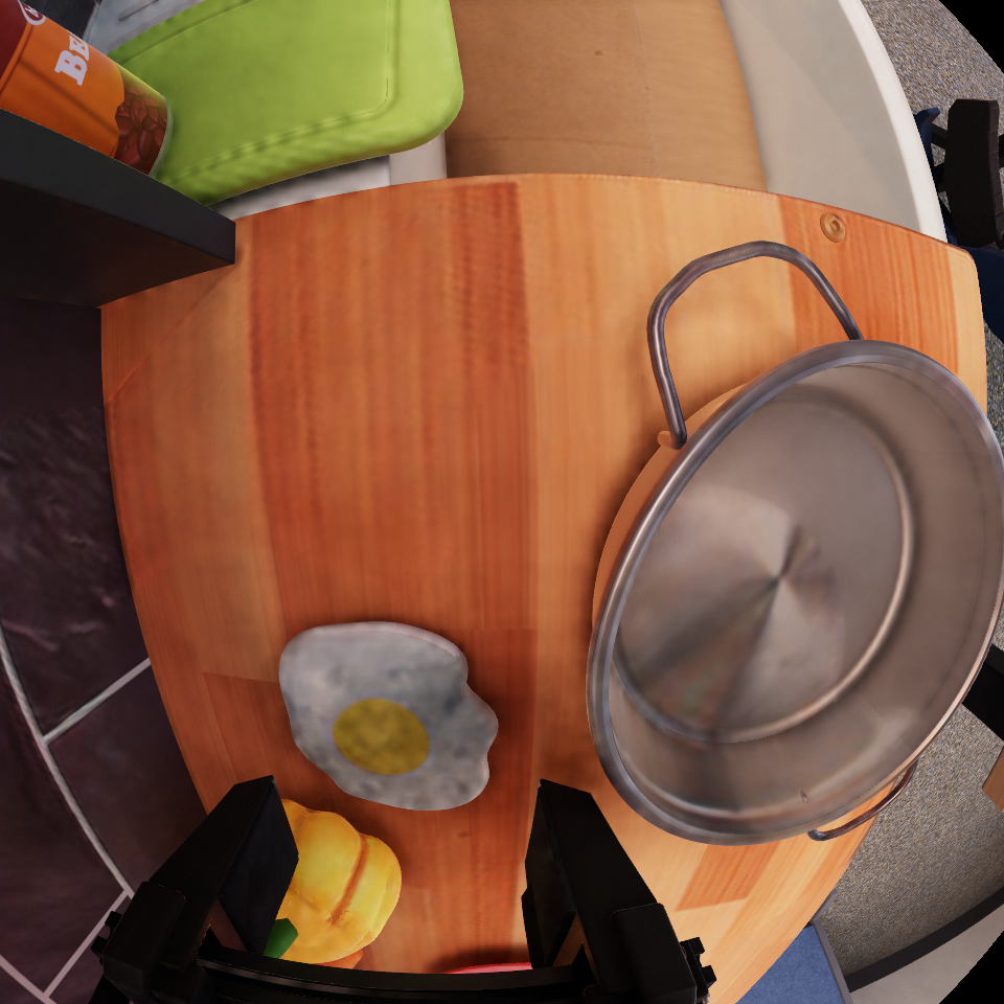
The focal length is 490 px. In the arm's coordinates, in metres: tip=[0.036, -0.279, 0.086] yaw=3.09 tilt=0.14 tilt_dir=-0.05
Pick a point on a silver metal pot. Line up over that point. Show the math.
Silver metal pot: at (843, 597)
Where the gripper would land: (424, 776)
Offset right in the picture ≈ 0.099 m
Offset up in the picture ≈ 0.046 m
Picture right, in the arm's axes = (cos(yaw), sin(yaw)) = (cos(3.09), sin(3.09)) = (-0.999, 0.052)
Picture up, in the arm's axes = (-sin(yaw), cos(yaw)) = (-0.052, -0.999)
Move = offset right · picture right + offset up · picture up = 0.099 · (-0.999, 0.052) + 0.046 · (-0.052, -0.999) = (-0.101, -0.041) m
New position = tip + move = (0.036, -0.279) + (-0.101, -0.041) = (-0.065, -0.320) m
Length of the move = √((-0.101)² + (-0.041)²) = 0.109 m
Already lined up (within 0.02 m)? 0.109 ≥ 0.02, so no
